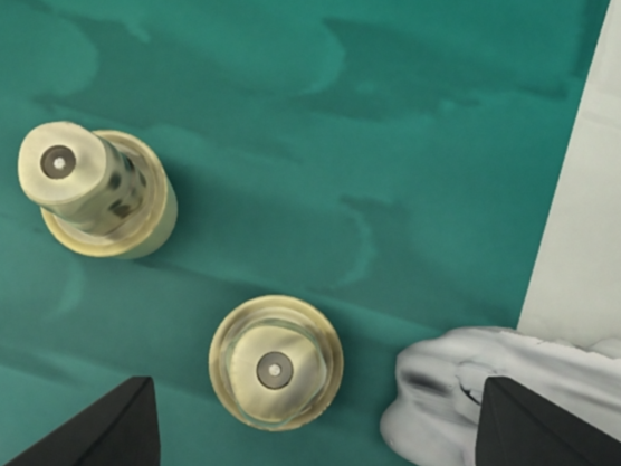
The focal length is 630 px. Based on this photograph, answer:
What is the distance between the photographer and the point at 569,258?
0.130 metres

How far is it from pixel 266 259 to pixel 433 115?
0.047 metres

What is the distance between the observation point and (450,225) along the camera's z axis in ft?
0.429

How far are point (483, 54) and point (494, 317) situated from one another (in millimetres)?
56

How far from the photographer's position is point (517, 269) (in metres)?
0.130

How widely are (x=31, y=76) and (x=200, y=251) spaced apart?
0.172 ft

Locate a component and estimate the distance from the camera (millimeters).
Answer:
(269, 384), 86 millimeters

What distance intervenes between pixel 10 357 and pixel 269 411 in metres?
0.066

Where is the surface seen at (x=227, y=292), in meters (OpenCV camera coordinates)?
(-0.017, 0.012, 0.127)

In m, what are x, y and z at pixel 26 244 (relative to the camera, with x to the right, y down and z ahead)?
(-0.058, 0.002, 0.126)

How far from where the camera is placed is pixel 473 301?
12.9 cm

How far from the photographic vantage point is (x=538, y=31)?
0.137m

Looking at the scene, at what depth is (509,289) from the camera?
5.09 inches

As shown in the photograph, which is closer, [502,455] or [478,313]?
[502,455]

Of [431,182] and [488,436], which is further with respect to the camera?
[431,182]

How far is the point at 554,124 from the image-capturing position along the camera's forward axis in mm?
134

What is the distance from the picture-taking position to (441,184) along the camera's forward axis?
0.432ft
